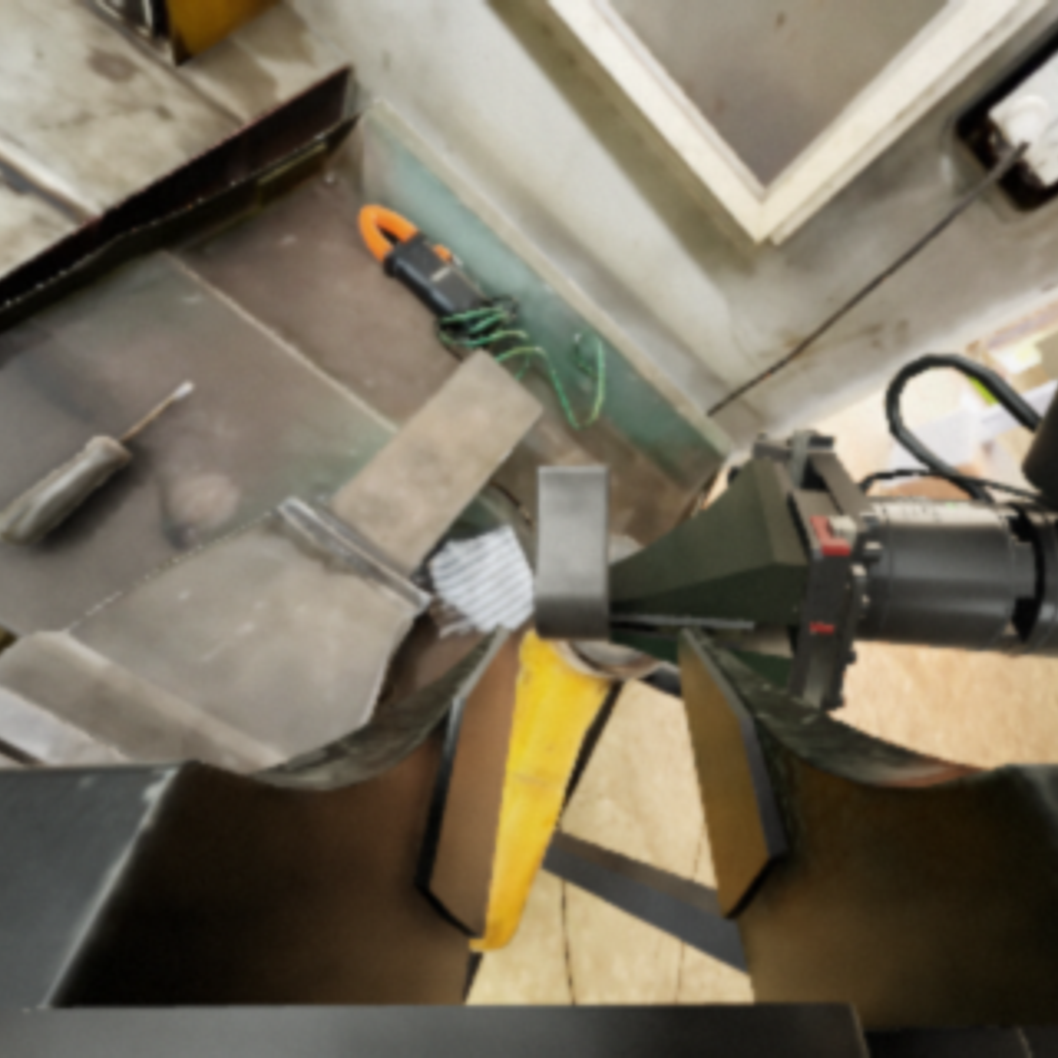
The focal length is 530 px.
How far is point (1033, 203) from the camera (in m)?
0.468
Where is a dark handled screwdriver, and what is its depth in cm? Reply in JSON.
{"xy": [8, 527], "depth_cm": 29.8}
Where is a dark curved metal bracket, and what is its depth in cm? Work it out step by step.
Location: (583, 590)
Edges: (569, 641), (573, 466)
Span in the image = sqrt((573 - 569)**2 + (641 - 466)**2) = 175 px
Real span ~ 5.2 cm
Depth = focal length * real span / span in the image = 530 * 5.2 / 175 = 15.7 cm
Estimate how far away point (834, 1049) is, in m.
0.025
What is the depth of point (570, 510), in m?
0.159
